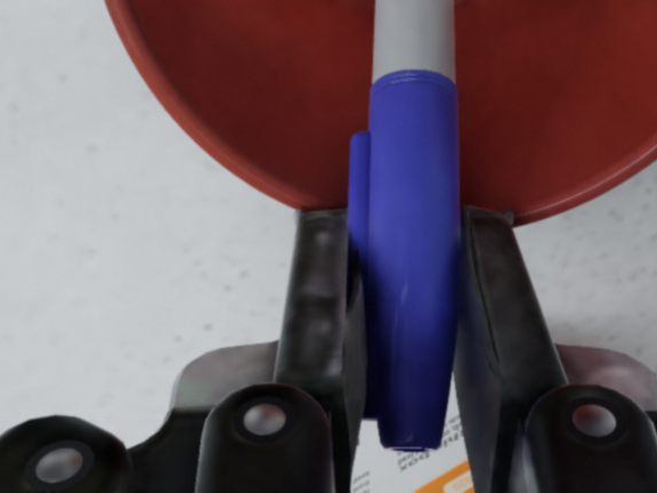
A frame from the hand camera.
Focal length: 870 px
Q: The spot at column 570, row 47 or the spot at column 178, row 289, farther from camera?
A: spot at column 178, row 289
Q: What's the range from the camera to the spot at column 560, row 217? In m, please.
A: 0.223
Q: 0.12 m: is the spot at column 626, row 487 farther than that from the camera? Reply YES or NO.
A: NO
